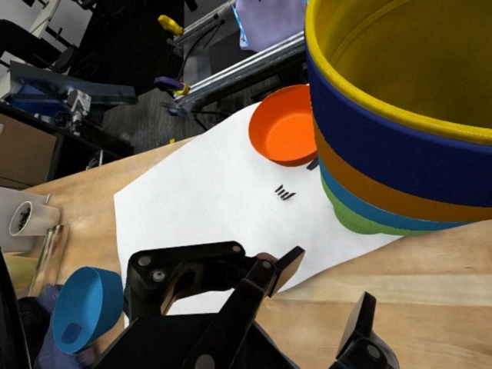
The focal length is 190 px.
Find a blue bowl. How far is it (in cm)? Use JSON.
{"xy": [86, 300], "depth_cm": 35.6}
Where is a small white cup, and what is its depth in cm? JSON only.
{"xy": [29, 217], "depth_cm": 43.4}
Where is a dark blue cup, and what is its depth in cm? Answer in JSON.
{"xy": [363, 142], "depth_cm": 4.8}
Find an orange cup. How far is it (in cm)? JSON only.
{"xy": [397, 200], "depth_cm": 6.3}
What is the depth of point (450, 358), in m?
0.174
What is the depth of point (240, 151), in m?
0.326
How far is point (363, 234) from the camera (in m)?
0.227
